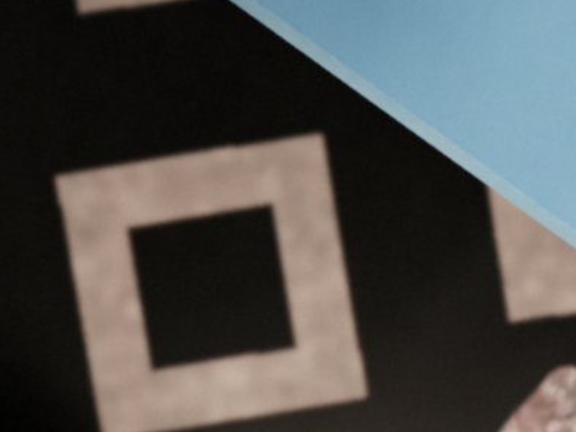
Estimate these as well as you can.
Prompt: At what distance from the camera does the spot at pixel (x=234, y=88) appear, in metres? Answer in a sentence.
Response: The spot at pixel (x=234, y=88) is at a depth of 0.900 m.

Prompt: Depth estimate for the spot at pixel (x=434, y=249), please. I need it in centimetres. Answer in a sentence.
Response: The spot at pixel (x=434, y=249) is at a depth of 89.7 cm.

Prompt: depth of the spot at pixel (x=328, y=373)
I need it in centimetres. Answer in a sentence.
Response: Along the camera's viewing axis, the spot at pixel (x=328, y=373) is 88.9 cm out.

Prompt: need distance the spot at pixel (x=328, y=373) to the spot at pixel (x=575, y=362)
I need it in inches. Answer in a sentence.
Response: The real-world distance between the spot at pixel (x=328, y=373) and the spot at pixel (x=575, y=362) is approximately 9.7 in.

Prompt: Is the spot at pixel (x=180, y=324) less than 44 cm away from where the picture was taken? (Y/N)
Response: N.

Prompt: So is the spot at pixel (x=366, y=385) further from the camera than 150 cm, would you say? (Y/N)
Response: N.

